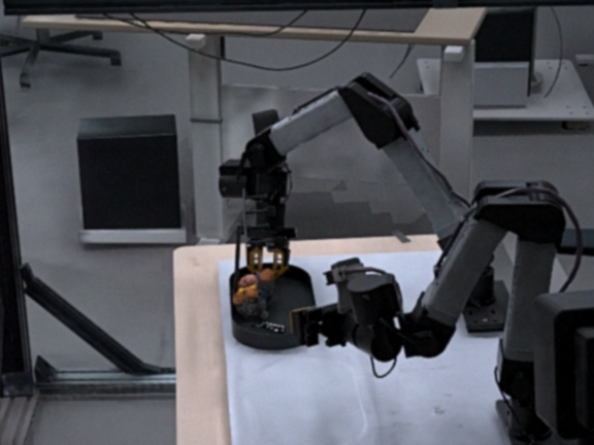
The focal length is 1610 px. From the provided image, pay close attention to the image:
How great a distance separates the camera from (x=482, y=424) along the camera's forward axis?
2543 millimetres

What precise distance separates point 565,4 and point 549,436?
1374 millimetres

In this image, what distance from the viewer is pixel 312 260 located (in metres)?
3.120

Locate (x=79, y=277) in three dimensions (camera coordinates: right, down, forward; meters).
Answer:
(-0.615, 0.156, 4.558)

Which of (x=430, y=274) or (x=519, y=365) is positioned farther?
(x=430, y=274)

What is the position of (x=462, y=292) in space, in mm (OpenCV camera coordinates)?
(243, 102, 2371)

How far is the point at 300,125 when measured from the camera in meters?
2.896

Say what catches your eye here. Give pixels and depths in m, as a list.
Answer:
- plush dog toy (246, 305): 2.862 m

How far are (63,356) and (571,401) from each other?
9.058ft

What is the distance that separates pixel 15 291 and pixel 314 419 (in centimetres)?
142.5

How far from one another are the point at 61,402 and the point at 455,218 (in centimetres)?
144.2

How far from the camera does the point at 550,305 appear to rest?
4.975 feet

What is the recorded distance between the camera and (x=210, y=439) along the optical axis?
255.5 centimetres

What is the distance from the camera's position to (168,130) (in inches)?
182.99

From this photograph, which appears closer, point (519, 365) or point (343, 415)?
point (519, 365)

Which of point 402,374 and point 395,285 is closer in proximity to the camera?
point 395,285

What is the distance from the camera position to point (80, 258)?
15.357 feet

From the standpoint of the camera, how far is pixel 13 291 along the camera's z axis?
3.803 m
